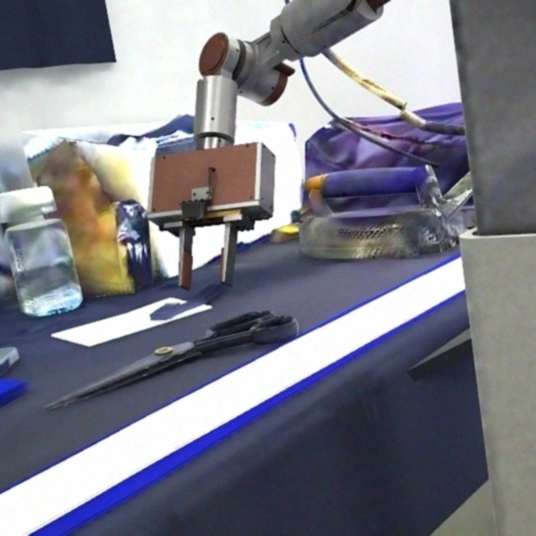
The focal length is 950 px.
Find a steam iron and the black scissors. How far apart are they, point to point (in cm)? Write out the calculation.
Steam iron: at (355, 228), depth ≈ 123.3 cm
Black scissors: at (245, 329), depth ≈ 89.0 cm
Gap in the image plane ≈ 16.3 cm
Depth gap = 123.3 - 89.0 = 34.3 cm
Straight-line distance = sqrt(gap in the image plane^2 + depth gap^2) = sqrt(16.3^2 + 34.3^2) = 38.0 cm
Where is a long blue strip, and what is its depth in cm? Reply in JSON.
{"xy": [83, 515], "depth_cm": 53.9}
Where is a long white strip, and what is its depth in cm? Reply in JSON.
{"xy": [288, 359], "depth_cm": 78.3}
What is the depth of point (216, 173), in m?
1.148
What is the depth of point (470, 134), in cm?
54.7
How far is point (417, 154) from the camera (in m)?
1.447
